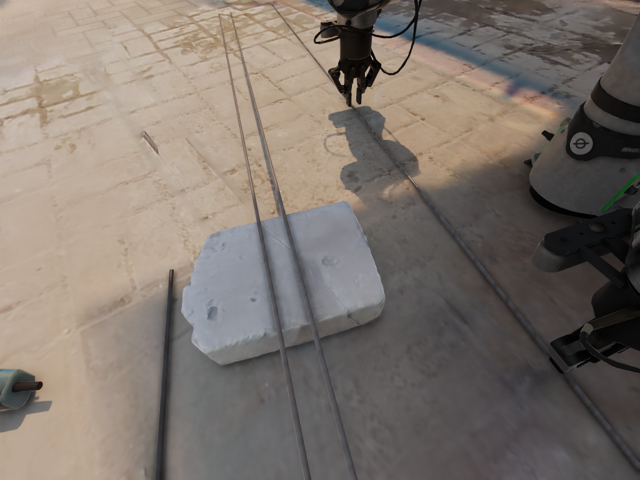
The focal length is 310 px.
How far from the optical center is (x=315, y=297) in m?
0.42

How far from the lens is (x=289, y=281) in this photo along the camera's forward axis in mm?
436

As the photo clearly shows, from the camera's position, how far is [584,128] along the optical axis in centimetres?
47.0

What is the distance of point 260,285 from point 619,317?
379 millimetres

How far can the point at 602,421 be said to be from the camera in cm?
37.0

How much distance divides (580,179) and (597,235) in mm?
263

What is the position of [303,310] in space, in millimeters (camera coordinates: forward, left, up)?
(407, 22, -93)

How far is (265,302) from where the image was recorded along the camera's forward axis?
0.42 metres

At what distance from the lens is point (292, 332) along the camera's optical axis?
1.337 feet

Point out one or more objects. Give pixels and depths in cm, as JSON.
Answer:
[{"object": "long dark grey strand", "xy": [159, 445], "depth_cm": 37.8}]

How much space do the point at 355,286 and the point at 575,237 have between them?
0.25 m

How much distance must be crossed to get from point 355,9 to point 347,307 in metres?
0.51

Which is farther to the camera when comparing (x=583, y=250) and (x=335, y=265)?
(x=335, y=265)

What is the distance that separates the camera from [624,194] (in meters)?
0.52

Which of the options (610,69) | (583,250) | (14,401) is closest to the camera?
(583,250)

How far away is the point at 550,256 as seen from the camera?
0.31 m

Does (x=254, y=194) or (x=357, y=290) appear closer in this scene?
(x=357, y=290)

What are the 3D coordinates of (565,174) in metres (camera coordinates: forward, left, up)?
(0.518, -0.412, 0.110)
